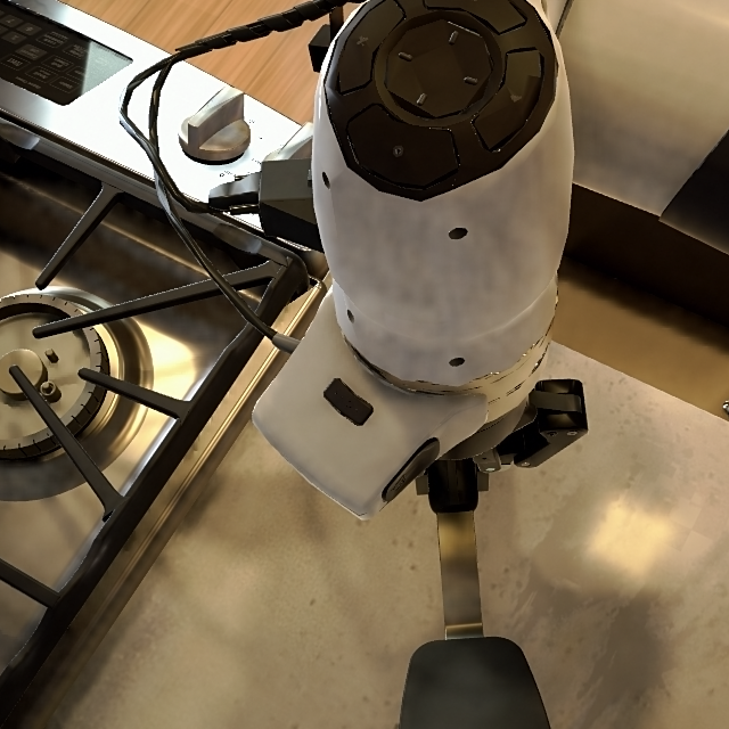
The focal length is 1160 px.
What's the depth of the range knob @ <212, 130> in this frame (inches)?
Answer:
Around 31.8 in
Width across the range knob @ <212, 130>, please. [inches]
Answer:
Around 2.1 in
